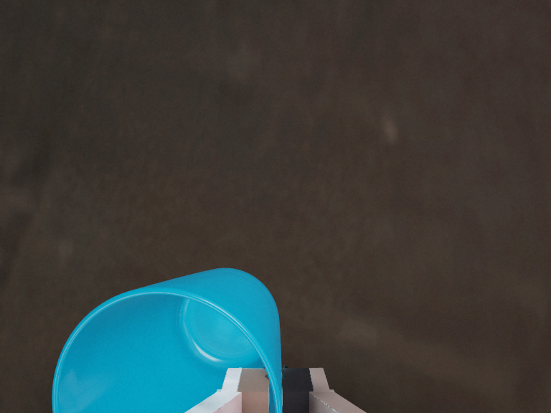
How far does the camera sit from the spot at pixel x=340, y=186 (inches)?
about 8.4 inches

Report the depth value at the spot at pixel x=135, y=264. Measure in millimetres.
about 229 millimetres

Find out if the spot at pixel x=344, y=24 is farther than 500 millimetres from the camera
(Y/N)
N

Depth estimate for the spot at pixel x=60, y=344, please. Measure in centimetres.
about 23.5 centimetres

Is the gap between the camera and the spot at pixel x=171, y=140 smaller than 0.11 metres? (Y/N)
N

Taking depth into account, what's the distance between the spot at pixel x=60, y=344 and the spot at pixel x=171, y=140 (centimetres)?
about 16.6 centimetres

